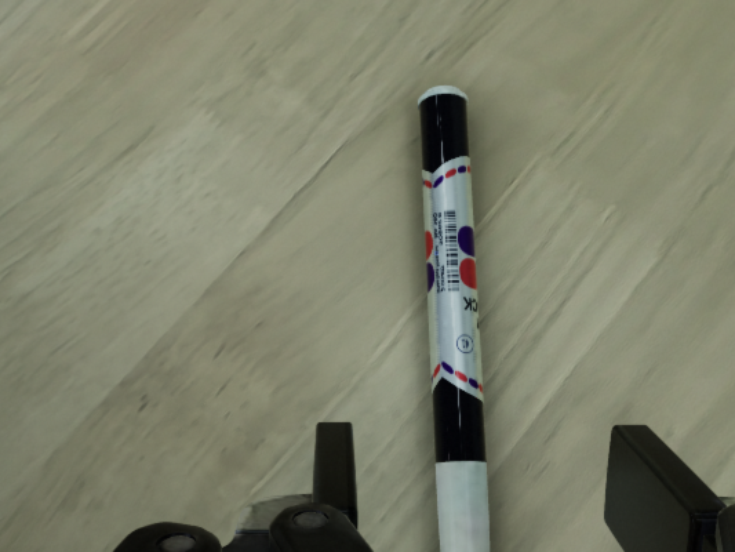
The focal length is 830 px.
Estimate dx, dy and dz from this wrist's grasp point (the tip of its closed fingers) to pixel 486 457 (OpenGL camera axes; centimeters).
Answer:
(1.1, -1.3, -6.5)

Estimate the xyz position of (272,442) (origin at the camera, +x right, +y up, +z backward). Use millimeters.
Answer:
(-28, -49, -243)

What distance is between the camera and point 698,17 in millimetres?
293

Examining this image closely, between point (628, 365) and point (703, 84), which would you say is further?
point (703, 84)

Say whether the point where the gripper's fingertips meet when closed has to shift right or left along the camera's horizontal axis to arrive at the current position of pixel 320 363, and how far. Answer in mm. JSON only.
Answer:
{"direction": "left", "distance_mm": 37}

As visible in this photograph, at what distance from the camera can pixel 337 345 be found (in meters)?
0.253

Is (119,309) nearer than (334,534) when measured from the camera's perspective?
No

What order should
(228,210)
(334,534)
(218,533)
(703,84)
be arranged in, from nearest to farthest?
(334,534), (218,533), (228,210), (703,84)

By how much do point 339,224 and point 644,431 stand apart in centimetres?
13.0

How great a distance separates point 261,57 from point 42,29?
3.01 inches

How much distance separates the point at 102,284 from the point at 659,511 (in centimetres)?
17.8

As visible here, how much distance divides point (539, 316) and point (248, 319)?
0.090m

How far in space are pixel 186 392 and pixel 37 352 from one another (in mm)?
47

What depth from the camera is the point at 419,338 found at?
0.834 ft

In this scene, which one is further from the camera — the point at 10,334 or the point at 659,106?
the point at 659,106

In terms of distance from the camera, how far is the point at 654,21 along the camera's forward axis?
0.291 meters

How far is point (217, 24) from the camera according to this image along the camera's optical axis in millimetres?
284

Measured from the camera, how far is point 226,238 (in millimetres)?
261

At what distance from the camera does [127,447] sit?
0.790ft

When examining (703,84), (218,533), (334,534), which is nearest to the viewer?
(334,534)

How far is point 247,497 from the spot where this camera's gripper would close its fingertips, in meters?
0.093

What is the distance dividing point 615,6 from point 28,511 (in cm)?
25.2

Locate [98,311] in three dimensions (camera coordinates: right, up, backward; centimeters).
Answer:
(-8.3, -1.1, -25.3)

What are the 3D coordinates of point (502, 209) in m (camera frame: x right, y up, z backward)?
(0.044, 0.022, -0.268)

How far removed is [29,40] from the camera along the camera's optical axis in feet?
0.917

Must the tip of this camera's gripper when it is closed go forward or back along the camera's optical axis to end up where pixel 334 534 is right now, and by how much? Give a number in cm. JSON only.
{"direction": "back", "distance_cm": 5.5}

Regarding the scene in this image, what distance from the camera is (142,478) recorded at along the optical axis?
23.9 centimetres
